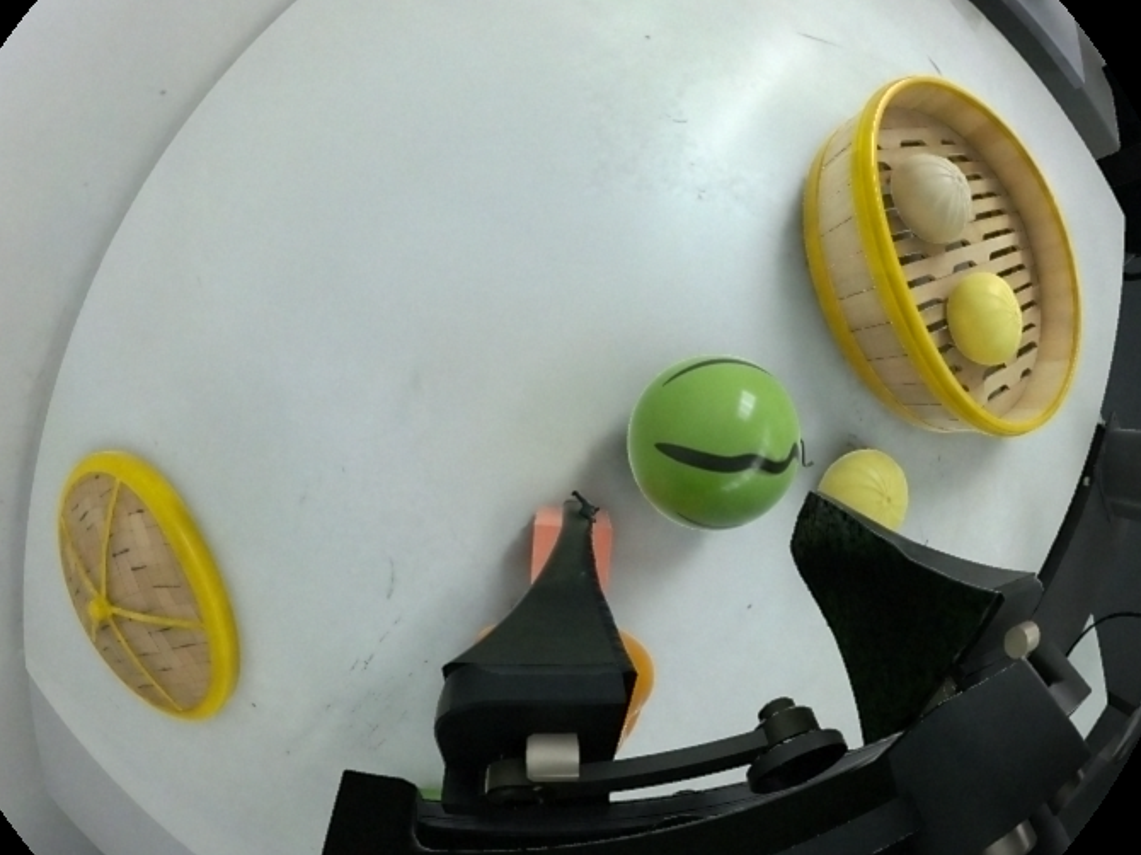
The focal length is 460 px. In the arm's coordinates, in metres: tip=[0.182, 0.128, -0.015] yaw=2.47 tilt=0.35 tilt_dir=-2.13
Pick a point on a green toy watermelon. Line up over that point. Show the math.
Green toy watermelon: pixel (724, 433)
Spot straight below the gripper: (661, 488)
Error right in the picture: about 0.018 m
Error up in the picture: about 0.022 m
Picture right, in the arm's axes = (cos(yaw), sin(yaw)) = (cos(2.47), sin(2.47)) = (-0.783, 0.622)
Picture up, in the arm's axes = (-sin(yaw), cos(yaw)) = (-0.622, -0.783)
Move = error right * picture right + error up * picture up = 0.018 * (-0.783, 0.622) + 0.022 * (-0.622, -0.783) = (-0.028, -0.006) m
New position = tip + move = (0.182, 0.128) + (-0.028, -0.006) = (0.154, 0.122) m
Length of the move = sqrt((-0.028)^2 + (-0.006)^2) = 0.029 m
Lined up to begin with (within 0.02 m)? 0.029 >= 0.02, so no
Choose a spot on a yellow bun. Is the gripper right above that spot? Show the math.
Yellow bun: pixel (971, 300)
Spot straight below the gripper: (661, 488)
Error right in the picture: about 0.187 m
Error up in the picture: about 0.095 m
Picture right, in the arm's axes = (cos(yaw), sin(yaw)) = (cos(2.47), sin(2.47)) = (-0.783, 0.622)
Picture up, in the arm's axes = (-sin(yaw), cos(yaw)) = (-0.622, -0.783)
Move = error right * picture right + error up * picture up = 0.187 * (-0.783, 0.622) + 0.095 * (-0.622, -0.783) = (-0.206, 0.042) m
New position = tip + move = (0.182, 0.128) + (-0.206, 0.042) = (-0.024, 0.170) m
Length of the move = sqrt((-0.206)^2 + 0.042^2) = 0.210 m
Lined up (within 0.02 m)? 0.210 >= 0.02, so no
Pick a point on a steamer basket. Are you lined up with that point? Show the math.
Steamer basket: pixel (952, 126)
Spot straight below the gripper: (661, 488)
Error right in the picture: about 0.234 m
Error up in the picture: about 0.233 m
Picture right, in the arm's axes = (cos(yaw), sin(yaw)) = (cos(2.47), sin(2.47)) = (-0.783, 0.622)
Picture up, in the arm's axes = (-sin(yaw), cos(yaw)) = (-0.622, -0.783)
Move = error right * picture right + error up * picture up = 0.234 * (-0.783, 0.622) + 0.233 * (-0.622, -0.783) = (-0.328, -0.037) m
New position = tip + move = (0.182, 0.128) + (-0.328, -0.037) = (-0.146, 0.091) m
Length of the move = sqrt((-0.328)^2 + (-0.037)^2) = 0.330 m
Lined up (within 0.02 m)? 0.330 >= 0.02, so no
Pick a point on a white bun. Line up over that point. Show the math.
White bun: pixel (918, 181)
Spot straight below the gripper: (661, 488)
Error right in the picture: about 0.150 m
Error up in the picture: about 0.155 m
Picture right, in the arm's axes = (cos(yaw), sin(yaw)) = (cos(2.47), sin(2.47)) = (-0.783, 0.622)
Picture up, in the arm's axes = (-sin(yaw), cos(yaw)) = (-0.622, -0.783)
Move = error right * picture right + error up * picture up = 0.150 * (-0.783, 0.622) + 0.155 * (-0.622, -0.783) = (-0.214, -0.028) m
New position = tip + move = (0.182, 0.128) + (-0.214, -0.028) = (-0.032, 0.100) m
Length of the move = sqrt((-0.214)^2 + (-0.028)^2) = 0.216 m
Lined up to begin with (within 0.02 m)? 0.216 >= 0.02, so no
